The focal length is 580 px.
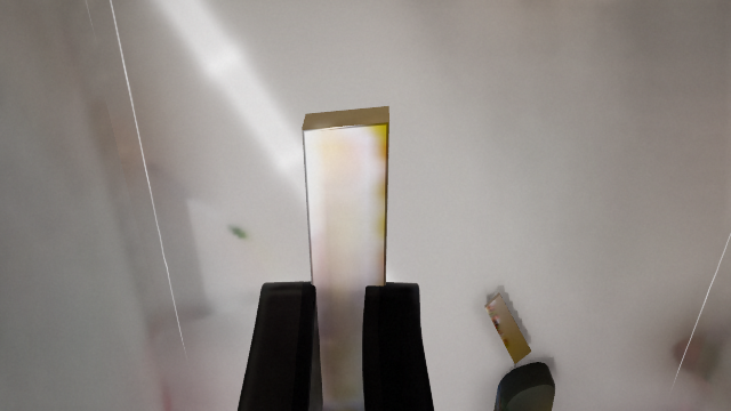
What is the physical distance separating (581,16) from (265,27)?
9.6cm

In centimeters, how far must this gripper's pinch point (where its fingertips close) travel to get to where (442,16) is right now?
12.2

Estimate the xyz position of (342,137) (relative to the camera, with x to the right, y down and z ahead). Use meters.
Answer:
(-0.002, -0.007, 0.062)

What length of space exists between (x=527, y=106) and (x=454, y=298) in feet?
0.269

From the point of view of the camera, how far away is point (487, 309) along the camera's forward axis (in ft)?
0.741

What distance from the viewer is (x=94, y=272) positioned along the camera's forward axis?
0.183m

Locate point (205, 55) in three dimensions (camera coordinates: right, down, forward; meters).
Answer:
(-0.050, -0.046, 0.179)

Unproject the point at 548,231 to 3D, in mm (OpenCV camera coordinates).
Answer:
(68, 9, 214)

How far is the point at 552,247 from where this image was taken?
218 millimetres

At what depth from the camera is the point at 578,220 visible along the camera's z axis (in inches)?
8.36

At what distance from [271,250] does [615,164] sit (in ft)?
0.414

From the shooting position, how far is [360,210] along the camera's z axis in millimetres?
66

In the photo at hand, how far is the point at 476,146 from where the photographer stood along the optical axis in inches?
7.74

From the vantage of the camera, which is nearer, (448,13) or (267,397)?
(267,397)

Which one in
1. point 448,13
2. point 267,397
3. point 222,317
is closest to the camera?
point 267,397

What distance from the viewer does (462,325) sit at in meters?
0.237

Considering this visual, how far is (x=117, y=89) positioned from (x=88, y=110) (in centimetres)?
1.1

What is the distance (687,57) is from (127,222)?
19.2 centimetres

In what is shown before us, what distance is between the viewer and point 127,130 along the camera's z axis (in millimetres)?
190

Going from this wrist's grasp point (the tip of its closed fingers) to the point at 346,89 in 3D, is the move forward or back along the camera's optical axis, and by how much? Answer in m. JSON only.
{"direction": "forward", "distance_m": 0.105}

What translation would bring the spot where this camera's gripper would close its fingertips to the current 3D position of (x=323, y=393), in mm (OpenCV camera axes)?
(-4, 9, 2)

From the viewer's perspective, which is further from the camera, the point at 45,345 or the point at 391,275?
the point at 391,275

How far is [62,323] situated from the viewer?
16.6 centimetres

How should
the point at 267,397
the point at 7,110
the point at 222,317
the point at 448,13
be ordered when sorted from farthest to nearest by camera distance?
1. the point at 222,317
2. the point at 448,13
3. the point at 7,110
4. the point at 267,397

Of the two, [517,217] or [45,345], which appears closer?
[45,345]

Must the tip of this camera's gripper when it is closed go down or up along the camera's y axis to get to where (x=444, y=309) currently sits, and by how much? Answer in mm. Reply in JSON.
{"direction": "down", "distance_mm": 24}

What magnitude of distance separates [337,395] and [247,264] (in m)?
0.143
